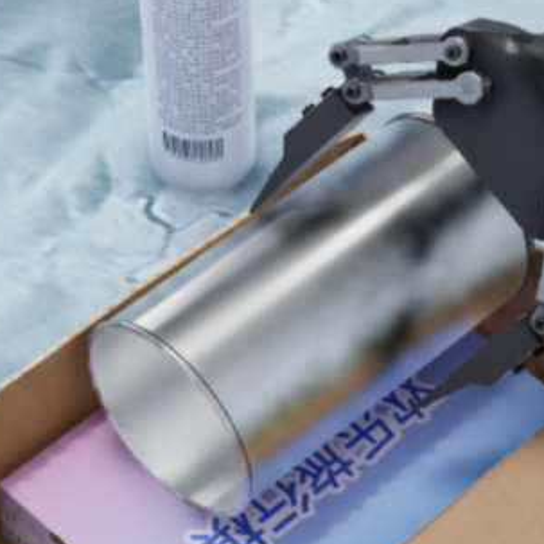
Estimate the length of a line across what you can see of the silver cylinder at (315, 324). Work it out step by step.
Physical size: about 8.0 cm
Edge pixels: (240, 228), (376, 402)
Size in pixels = sqrt((376 - 240)^2 + (402 - 228)^2) = 221 px
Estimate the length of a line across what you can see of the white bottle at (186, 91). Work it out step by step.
Physical size: about 4.4 cm
Edge pixels: (145, 92), (253, 90)
Size in pixels = sqrt((253 - 145)^2 + (92 - 90)^2) = 108 px
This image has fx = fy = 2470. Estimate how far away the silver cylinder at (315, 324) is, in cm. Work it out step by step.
Distance from the camera = focal length * physical size / size in pixels = 2470 * 8.0 / 221 = 89.4 cm
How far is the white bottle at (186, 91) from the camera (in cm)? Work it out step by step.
Distance from the camera = focal length * physical size / size in pixels = 2470 * 4.4 / 108 = 100.6 cm
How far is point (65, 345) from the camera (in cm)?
89.7
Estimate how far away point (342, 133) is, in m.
0.888
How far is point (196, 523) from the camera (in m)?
0.907
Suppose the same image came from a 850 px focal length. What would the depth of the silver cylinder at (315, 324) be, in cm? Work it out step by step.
Distance from the camera = focal length * physical size / size in pixels = 850 * 8.0 / 221 = 30.8 cm
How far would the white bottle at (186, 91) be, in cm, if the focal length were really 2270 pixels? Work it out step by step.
Distance from the camera = focal length * physical size / size in pixels = 2270 * 4.4 / 108 = 92.5 cm
